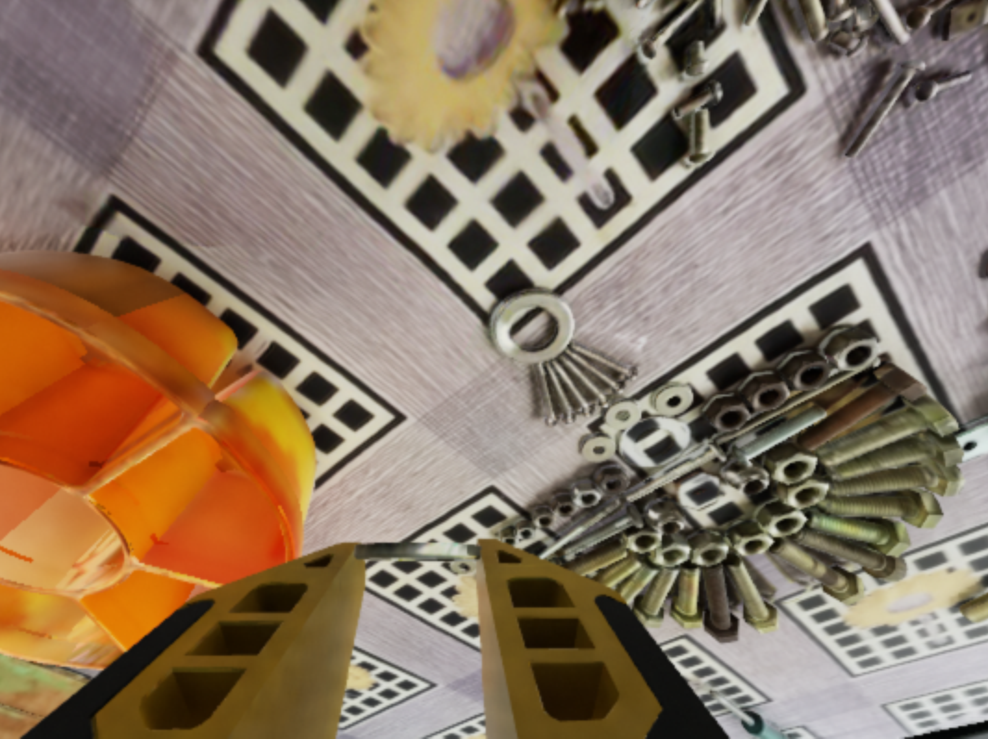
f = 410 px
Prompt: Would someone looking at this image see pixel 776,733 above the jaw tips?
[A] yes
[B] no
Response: [B] no

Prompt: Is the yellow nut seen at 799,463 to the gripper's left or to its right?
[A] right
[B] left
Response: [A] right

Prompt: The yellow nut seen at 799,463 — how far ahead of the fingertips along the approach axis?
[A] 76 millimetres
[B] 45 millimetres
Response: [A] 76 millimetres

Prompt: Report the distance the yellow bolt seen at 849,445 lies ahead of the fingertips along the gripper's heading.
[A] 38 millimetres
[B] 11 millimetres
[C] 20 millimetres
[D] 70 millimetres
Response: [D] 70 millimetres

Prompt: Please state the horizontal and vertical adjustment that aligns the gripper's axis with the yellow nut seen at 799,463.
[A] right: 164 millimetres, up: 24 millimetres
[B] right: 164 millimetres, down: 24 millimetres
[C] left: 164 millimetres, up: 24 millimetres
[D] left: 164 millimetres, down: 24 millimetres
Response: [B] right: 164 millimetres, down: 24 millimetres

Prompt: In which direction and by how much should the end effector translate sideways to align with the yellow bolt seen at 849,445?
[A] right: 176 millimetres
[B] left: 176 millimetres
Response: [A] right: 176 millimetres

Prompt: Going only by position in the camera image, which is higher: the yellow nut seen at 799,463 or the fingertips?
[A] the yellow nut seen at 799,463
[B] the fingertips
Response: [A] the yellow nut seen at 799,463

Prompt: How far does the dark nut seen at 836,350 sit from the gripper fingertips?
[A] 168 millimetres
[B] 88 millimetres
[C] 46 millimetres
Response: [A] 168 millimetres

